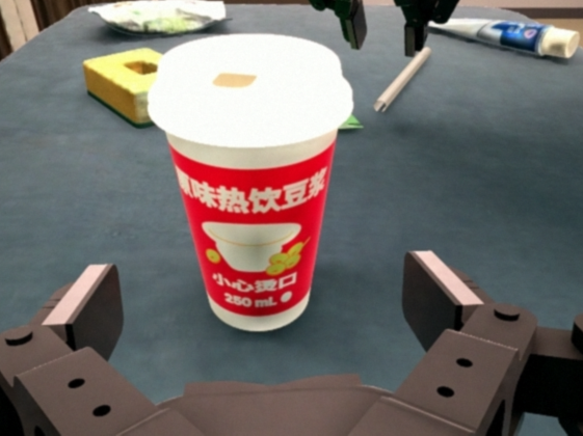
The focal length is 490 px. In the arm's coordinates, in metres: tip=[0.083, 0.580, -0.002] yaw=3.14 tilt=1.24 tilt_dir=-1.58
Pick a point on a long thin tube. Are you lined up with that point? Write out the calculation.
Long thin tube: at (402, 81)
Where the gripper would land if it went straight down: (266, 418)
Gap right in the picture ≈ 0.152 m
Gap up in the picture ≈ 0.348 m
Picture right, in the arm's axes = (cos(yaw), sin(yaw)) = (cos(3.14), sin(3.14)) = (-1.000, 0.002)
Picture up, in the arm's axes = (-sin(yaw), cos(yaw)) = (-0.002, -1.000)
Move = gap right × picture right + gap up × picture up = 0.152 × (-1.000, 0.002) + 0.348 × (-0.002, -1.000) = (-0.153, -0.348) m
Goal = tip + move = (0.083, 0.580) + (-0.153, -0.348) = (-0.070, 0.232) m
Distance to move = √((-0.153)² + (-0.348)²) = 0.380 m
Lined up (within 0.02 m)? 0.380 ≥ 0.02, so no
